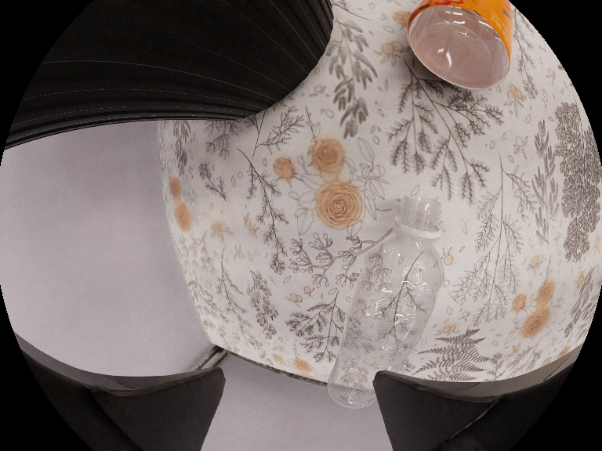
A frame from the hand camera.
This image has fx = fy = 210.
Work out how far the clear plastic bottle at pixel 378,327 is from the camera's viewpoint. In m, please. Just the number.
0.114
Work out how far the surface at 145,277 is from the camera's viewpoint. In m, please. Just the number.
0.263
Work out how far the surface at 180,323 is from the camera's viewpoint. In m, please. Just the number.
0.317
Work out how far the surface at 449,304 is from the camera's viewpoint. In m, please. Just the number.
0.149
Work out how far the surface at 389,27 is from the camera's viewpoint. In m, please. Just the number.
0.105
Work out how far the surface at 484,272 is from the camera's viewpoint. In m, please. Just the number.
0.130
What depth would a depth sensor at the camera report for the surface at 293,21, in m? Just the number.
0.080
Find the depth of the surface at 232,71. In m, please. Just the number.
0.090
